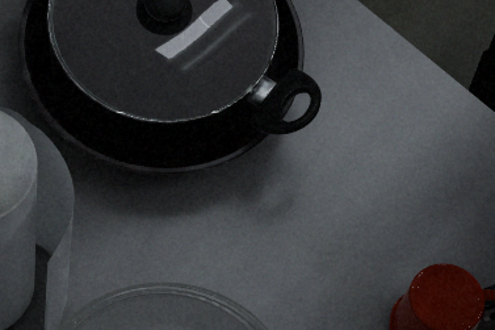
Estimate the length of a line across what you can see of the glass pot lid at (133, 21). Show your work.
Real span ≈ 24.7 cm
Endpoints: (47, 21), (278, 21)
Span in pixels = 278 − 47 = 231 px
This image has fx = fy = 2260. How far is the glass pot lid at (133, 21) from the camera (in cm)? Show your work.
Distance from the camera = focal length × real span / span in pixels = 2260 × 24.7 / 231 = 241.7 cm
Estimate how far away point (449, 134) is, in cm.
249.5
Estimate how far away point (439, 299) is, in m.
2.31
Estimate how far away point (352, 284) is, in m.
2.40
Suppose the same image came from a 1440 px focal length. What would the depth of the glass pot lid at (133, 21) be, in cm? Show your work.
Distance from the camera = focal length × real span / span in pixels = 1440 × 24.7 / 231 = 154.0 cm
